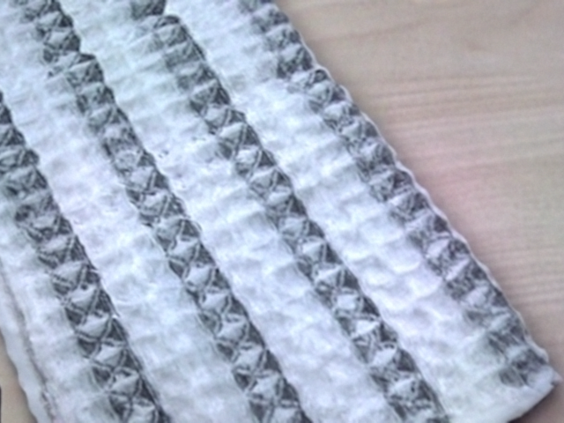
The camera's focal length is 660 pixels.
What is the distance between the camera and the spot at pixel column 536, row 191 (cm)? Depth: 23.3 centimetres.
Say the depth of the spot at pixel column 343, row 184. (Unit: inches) I'd say 8.8 inches.
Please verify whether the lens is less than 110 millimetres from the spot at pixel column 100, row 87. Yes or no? no
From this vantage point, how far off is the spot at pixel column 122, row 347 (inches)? Somewhere near 7.7 inches.
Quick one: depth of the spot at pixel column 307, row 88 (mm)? I'd say 236 millimetres.
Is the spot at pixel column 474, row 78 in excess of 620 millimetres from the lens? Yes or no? no
